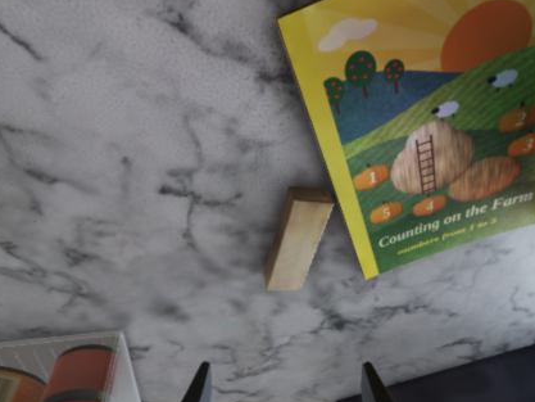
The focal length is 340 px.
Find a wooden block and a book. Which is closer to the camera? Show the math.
Wooden block: pixel (284, 271), depth ≈ 21.5 cm
Book: pixel (406, 112), depth ≈ 17.1 cm
Comparison: 17.1 < 21.5
Closer: book
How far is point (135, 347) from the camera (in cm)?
25.3
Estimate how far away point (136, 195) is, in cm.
17.9
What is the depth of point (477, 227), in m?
0.233
